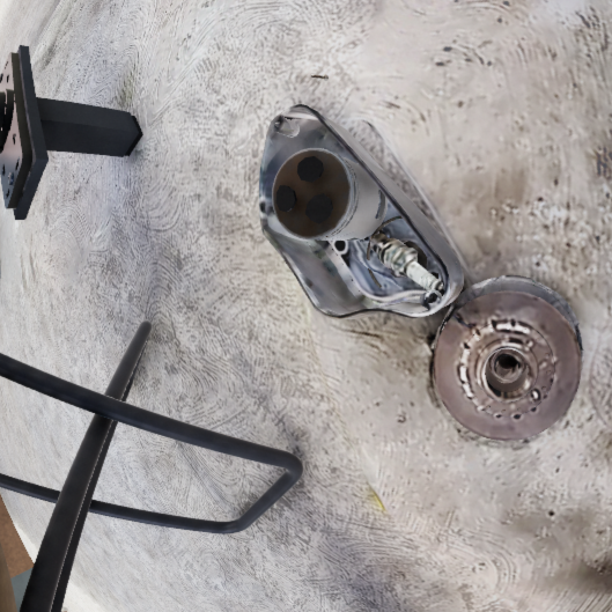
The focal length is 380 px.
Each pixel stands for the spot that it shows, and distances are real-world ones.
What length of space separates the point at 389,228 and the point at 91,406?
9.81 inches

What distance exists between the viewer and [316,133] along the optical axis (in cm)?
28.3

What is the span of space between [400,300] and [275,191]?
0.114m

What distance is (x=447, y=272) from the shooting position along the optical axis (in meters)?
0.203

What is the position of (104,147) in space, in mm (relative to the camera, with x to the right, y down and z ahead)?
(-234, -190, 382)

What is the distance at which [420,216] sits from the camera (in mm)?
236

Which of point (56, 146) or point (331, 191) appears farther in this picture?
point (56, 146)

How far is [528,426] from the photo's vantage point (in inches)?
7.87

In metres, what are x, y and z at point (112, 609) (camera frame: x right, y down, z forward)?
(-0.635, 1.003, 0.871)

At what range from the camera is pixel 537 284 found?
215mm

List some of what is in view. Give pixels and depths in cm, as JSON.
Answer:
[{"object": "spark plug", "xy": [386, 256], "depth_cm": 24.5}, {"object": "round metal disc", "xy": [557, 369], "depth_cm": 18.8}, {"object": "piston", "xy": [360, 197], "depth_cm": 22.1}]

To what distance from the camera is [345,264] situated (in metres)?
0.288

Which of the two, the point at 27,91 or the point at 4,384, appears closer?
the point at 27,91

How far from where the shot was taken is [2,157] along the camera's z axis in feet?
0.912

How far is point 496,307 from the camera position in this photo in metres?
0.205

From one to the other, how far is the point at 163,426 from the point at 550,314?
271 mm

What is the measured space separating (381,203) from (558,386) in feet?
0.550

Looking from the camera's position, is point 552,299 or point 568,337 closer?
point 568,337
